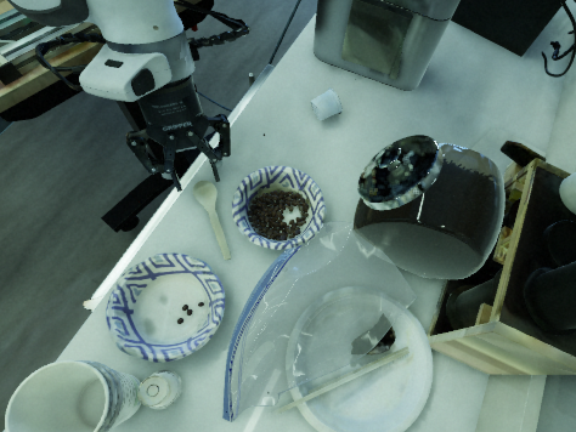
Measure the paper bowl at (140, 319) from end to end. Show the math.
Real size ≈ 15.2 cm
Opposite edges: (148, 360), (184, 253)
Apparent size = √((184 − 148)² + (360 − 253)²) = 113 px
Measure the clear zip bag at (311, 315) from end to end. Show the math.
Real size ≈ 31.9 cm
Opposite edges: (223, 404), (379, 248)
Apparent size = √((379 − 223)² + (404 − 248)²) = 221 px
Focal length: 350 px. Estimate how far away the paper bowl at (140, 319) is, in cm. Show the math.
Distance = focal length × real size / apparent size = 350 × 15.2 / 113 = 47.1 cm
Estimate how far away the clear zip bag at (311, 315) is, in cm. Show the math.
Distance = focal length × real size / apparent size = 350 × 31.9 / 221 = 50.5 cm
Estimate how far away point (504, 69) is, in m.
0.843
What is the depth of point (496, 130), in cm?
76.1
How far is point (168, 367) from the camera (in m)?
0.504
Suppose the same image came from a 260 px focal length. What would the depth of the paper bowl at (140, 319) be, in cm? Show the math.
Distance = focal length × real size / apparent size = 260 × 15.2 / 113 = 35.0 cm
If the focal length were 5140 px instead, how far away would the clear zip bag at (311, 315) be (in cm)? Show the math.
Distance = focal length × real size / apparent size = 5140 × 31.9 / 221 = 741.9 cm
